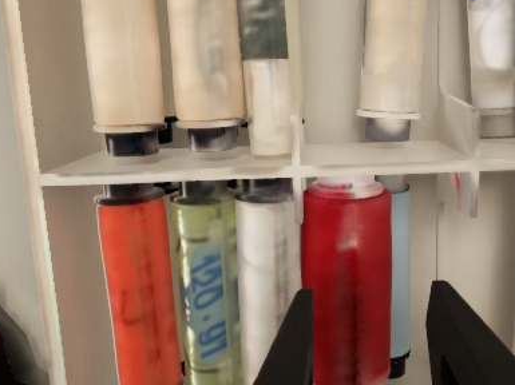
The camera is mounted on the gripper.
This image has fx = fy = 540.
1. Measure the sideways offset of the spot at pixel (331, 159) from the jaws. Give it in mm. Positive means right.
-9
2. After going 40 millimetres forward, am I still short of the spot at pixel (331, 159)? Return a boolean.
False
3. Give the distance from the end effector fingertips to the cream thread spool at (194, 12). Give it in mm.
72
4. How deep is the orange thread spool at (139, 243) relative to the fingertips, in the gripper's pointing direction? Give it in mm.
7
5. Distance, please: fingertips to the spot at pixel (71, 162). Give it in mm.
76
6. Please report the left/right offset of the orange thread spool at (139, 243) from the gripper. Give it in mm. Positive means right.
-50
